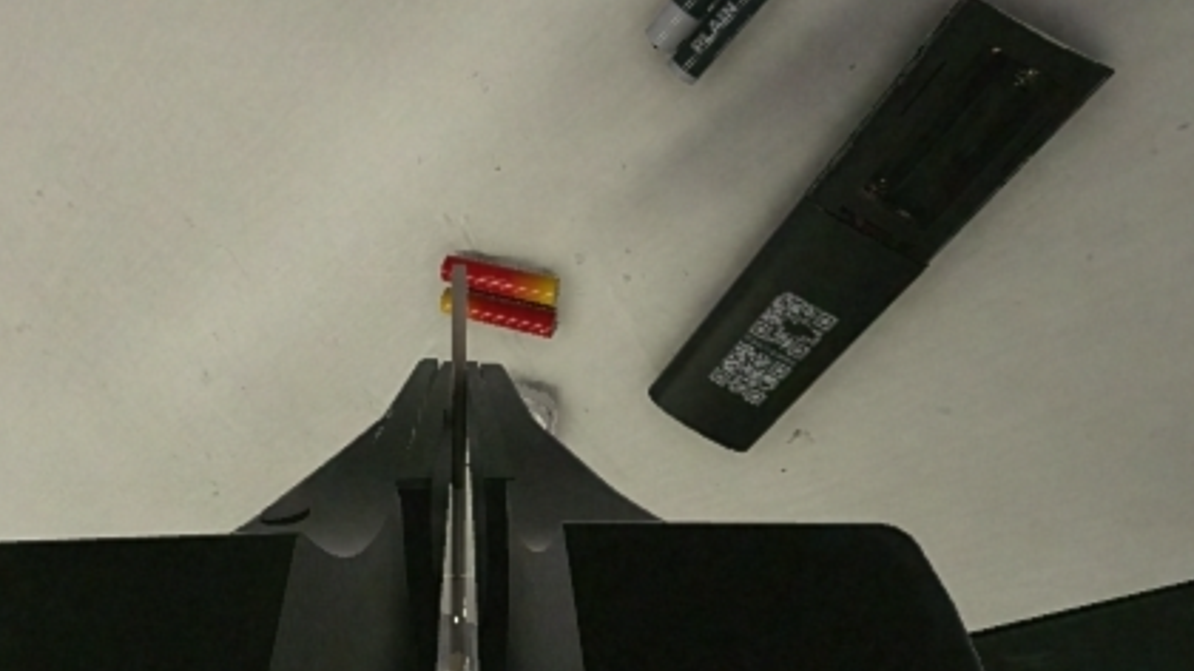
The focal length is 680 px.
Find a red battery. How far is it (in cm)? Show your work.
Position in the image: (501, 282)
Edge pixels: (441, 266), (559, 292)
Size in pixels = sqrt((559 - 441)^2 + (292 - 266)^2) = 121 px
True size ≈ 4.4 cm
Distance = focal length * true size / size in pixels = 680 * 4.4 / 121 = 24.7 cm
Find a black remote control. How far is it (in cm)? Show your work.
Position in the image: (953, 132)
Edge pixels: (682, 424), (1039, 31)
Size in pixels = sqrt((1039 - 682)^2 + (424 - 31)^2) = 531 px
True size ≈ 14.9 cm
Distance = focal length * true size / size in pixels = 680 * 14.9 / 531 = 19.1 cm
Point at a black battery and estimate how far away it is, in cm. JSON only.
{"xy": [714, 41], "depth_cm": 18.7}
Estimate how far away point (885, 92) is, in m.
0.181
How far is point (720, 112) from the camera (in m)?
0.204
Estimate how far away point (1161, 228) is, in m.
0.183
